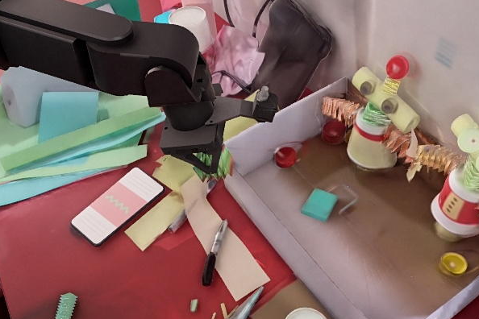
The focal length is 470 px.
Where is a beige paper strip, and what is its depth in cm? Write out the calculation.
Position in the image: (239, 260)
Opposite edges: (219, 275), (249, 252)
Size in the image = √((249 − 219)² + (275 − 252)²) = 38 px
Physical size ≈ 5.5 cm
Distance = focal length × physical size ÷ size in the image = 470 × 5.5 ÷ 38 = 68.0 cm
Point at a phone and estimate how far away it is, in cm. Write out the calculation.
Position in the image: (97, 217)
Opposite edges: (82, 236), (152, 177)
Size in the image = √((152 − 82)² + (236 − 177)²) = 92 px
Physical size ≈ 14.5 cm
Distance = focal length × physical size ÷ size in the image = 470 × 14.5 ÷ 92 = 74.1 cm
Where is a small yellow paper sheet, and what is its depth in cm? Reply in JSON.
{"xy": [164, 214], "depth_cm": 74.8}
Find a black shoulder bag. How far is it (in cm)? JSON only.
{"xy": [276, 65], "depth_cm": 85.5}
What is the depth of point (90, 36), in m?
0.47
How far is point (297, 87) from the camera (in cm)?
83.0
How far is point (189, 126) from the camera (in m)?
0.55
